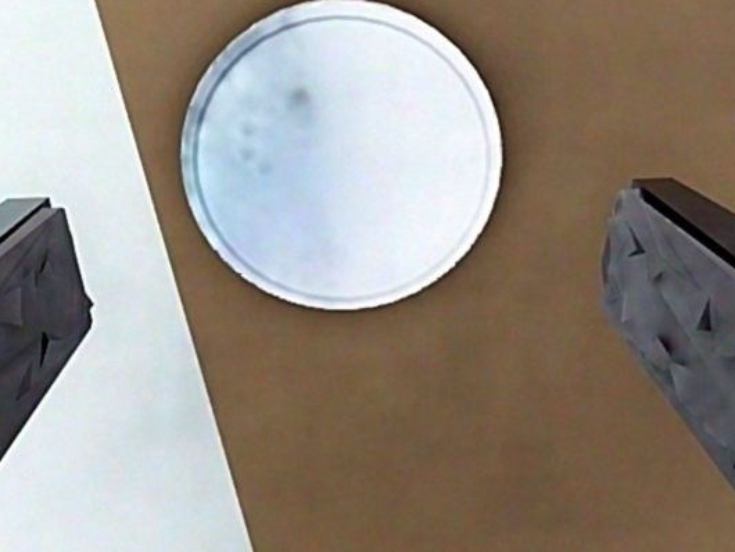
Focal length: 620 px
1. Find the distance between the white disc seen at 372,162 and the camera. In cm, please.
9.7
2. I want to know how far the spot at pixel 352,225 is from the camera. In cm, please.
10.2
3. In this picture, how far from the camera is the spot at pixel 696,476 in cm?
14.0
4. depth from camera for the spot at pixel 469,20
In cm, please.
9.3
5. What's the 3D distance the white disc seen at 372,162 to the spot at pixel 423,45 in cm?
1.9
6. distance camera the spot at pixel 423,45
In cm, please.
8.9
7. Depth reading at the spot at pixel 117,326 in cm?
11.6
